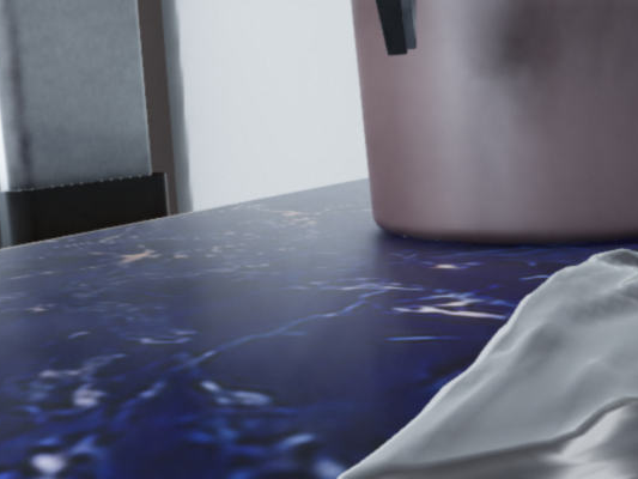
> What's the distance to the spot at x=444, y=202 from the camera position, in mm?
339
> What's the distance to the spot at x=372, y=175 from the camera position, in mm?
385
> What's the distance to the spot at x=624, y=235 from the camera position, in mm?
325
> What's the distance to the spot at x=78, y=70 from the camera position, in mm?
564
> What's the distance to the spot at x=456, y=153 from the camera position, in mm?
331
